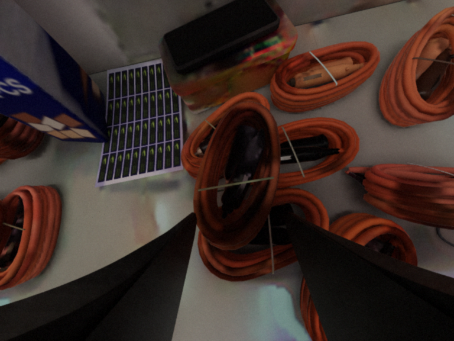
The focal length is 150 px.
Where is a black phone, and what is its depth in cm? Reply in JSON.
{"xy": [231, 17], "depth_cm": 19.5}
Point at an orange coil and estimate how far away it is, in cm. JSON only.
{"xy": [260, 151], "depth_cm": 14.6}
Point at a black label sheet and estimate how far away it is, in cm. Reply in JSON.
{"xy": [152, 99], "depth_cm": 26.4}
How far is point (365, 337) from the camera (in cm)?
5.4
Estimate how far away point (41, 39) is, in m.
0.173
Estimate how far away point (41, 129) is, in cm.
24.2
